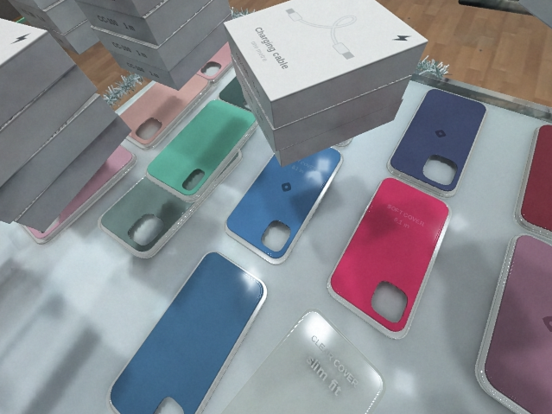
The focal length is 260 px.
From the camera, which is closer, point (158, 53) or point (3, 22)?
point (3, 22)

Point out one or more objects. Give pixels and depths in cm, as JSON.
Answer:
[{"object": "white cable box", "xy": [313, 41], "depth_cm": 11.8}]

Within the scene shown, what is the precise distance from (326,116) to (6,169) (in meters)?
0.157

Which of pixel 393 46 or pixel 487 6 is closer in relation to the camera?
pixel 393 46

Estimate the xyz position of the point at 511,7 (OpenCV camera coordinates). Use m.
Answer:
(0.170, -0.144, 0.172)

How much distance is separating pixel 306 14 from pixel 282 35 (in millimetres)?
21

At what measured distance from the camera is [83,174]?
16.0cm

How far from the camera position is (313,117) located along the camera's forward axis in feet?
0.416

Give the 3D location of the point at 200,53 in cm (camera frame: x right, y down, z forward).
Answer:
(-6.0, -12.2, 19.0)

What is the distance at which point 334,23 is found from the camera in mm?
122

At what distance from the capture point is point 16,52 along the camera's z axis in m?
0.104

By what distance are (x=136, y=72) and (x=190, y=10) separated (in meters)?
0.072

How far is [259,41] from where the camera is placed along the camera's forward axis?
4.77 inches

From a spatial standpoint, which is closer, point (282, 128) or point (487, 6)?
point (282, 128)

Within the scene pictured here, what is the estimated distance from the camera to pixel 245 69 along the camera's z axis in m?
0.127

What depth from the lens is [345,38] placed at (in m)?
0.117

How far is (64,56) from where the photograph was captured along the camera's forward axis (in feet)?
0.392

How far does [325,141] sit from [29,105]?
0.151 metres
